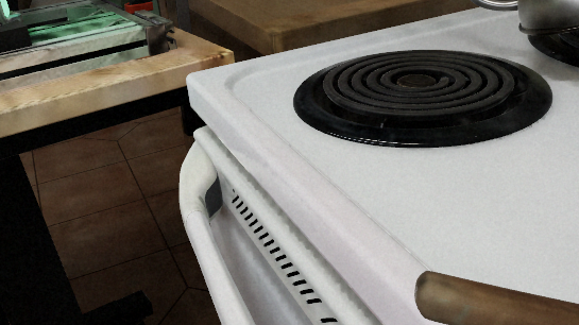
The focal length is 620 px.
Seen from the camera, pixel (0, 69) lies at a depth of 66cm.
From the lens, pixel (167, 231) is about 199cm away.
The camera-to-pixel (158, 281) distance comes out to 176cm.
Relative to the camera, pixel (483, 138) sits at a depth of 40cm.
